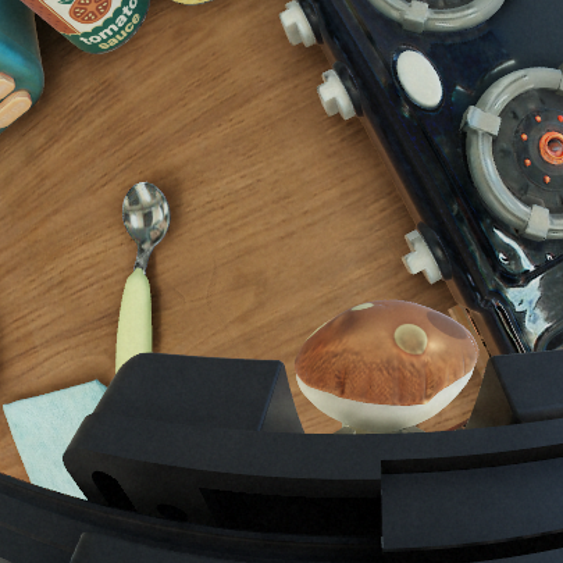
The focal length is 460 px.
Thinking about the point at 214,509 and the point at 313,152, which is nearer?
the point at 214,509

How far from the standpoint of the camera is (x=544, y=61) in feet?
0.569

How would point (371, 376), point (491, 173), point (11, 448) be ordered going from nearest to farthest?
point (371, 376) → point (491, 173) → point (11, 448)

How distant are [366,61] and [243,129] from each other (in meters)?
0.086

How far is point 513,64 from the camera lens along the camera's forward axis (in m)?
0.177

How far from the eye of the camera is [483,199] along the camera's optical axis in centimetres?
18.4

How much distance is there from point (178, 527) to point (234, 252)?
8.68 inches

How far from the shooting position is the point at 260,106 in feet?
0.821

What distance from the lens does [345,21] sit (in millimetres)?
195

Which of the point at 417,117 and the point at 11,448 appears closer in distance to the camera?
the point at 417,117

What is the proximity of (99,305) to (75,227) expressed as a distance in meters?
0.051

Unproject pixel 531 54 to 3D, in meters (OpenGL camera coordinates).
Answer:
(0.116, 0.104, -0.175)

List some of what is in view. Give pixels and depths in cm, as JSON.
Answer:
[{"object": "spoon", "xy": [134, 320], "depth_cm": 25.4}, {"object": "black toy stove", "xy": [555, 138], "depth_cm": 17.0}]

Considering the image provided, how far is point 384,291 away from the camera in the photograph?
24.1cm

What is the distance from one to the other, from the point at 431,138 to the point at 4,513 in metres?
0.196

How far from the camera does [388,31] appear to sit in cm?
18.8

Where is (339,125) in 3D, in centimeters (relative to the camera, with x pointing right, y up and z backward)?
(3.1, 8.5, -24.2)

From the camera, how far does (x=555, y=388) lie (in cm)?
4.0
